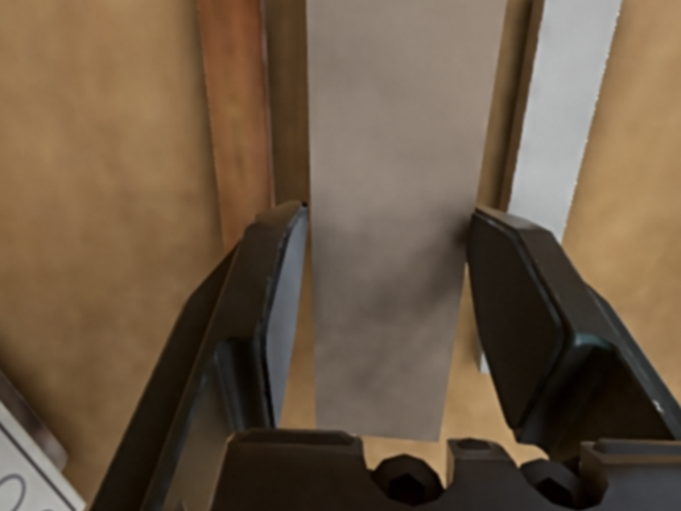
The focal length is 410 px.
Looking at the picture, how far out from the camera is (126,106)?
4.83 inches

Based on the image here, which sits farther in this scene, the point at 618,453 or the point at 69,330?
the point at 69,330

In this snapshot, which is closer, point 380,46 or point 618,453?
point 618,453

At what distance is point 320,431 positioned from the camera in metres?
0.031

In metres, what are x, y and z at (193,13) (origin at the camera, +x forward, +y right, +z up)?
(0.110, -0.040, 0.068)

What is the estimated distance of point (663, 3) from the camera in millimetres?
103

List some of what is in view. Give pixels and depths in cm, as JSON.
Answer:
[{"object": "long grey bar", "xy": [565, 25], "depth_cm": 9.9}, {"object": "flat rectangular board", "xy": [412, 17], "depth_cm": 7.8}]

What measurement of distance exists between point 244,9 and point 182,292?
3.83 inches

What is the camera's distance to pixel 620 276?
0.143m

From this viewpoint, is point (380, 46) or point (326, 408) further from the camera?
point (326, 408)

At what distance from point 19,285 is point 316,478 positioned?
17.0 centimetres

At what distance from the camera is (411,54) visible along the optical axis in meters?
0.081

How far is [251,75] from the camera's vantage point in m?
0.108

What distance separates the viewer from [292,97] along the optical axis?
0.391ft

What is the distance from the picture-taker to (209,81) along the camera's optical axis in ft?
0.358

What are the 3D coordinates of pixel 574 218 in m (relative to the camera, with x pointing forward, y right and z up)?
(0.134, 0.079, 0.014)

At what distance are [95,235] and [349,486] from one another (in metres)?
0.145
